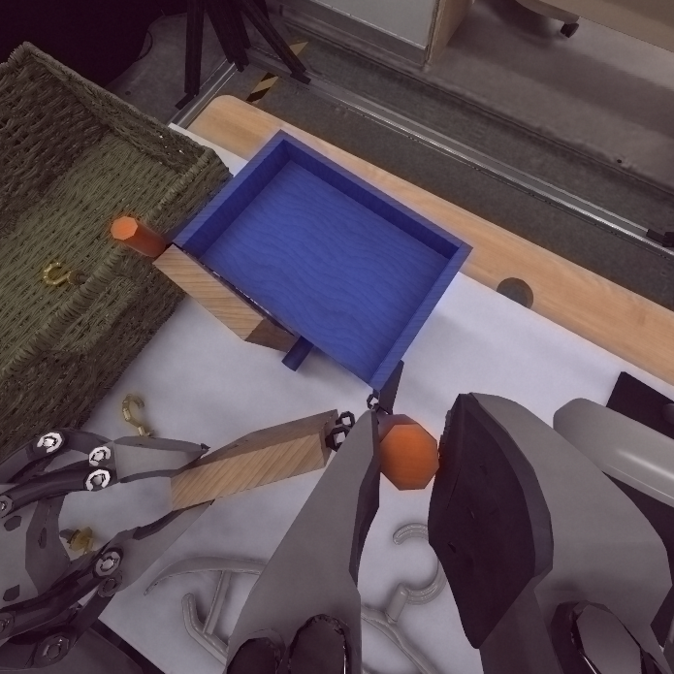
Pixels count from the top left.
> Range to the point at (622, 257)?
The depth is 92.8 centimeters.
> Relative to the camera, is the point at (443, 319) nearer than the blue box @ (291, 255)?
no
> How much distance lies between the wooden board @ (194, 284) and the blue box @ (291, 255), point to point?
Best guess: 6.7 centimeters.
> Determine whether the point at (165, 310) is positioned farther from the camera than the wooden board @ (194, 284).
yes
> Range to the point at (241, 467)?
Roughly 19.0 centimeters.
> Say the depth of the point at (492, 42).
About 104.2 centimeters.
